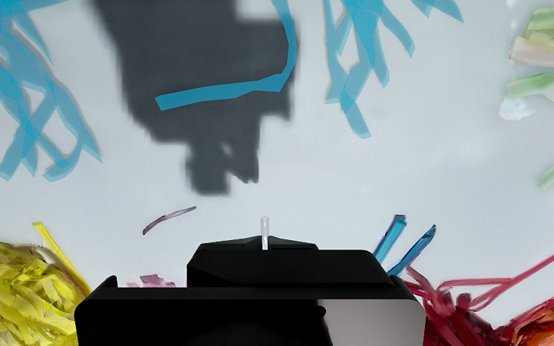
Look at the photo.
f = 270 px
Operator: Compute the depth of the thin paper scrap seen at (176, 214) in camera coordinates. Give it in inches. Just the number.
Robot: 9
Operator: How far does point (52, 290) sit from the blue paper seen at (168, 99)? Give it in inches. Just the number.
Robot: 8
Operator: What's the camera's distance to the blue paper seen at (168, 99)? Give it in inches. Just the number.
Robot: 7
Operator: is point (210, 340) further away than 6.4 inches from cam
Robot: no
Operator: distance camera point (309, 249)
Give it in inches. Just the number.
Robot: 4
